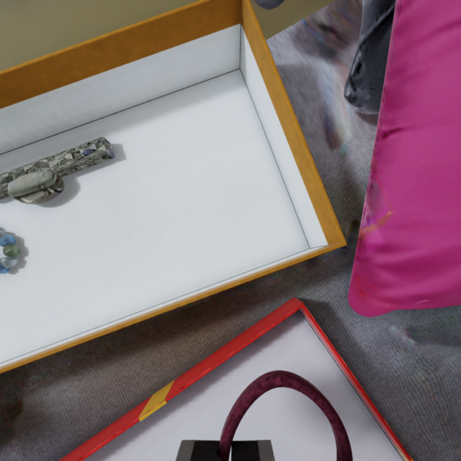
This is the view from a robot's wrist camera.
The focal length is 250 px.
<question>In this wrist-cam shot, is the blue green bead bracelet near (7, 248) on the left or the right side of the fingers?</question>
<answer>Should be left.</answer>
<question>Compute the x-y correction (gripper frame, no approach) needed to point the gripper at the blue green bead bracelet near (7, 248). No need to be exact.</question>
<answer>Shift 18 centimeters to the left and 8 centimeters up.</answer>
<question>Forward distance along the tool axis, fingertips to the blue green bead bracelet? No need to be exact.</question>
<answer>About 10 centimeters.</answer>
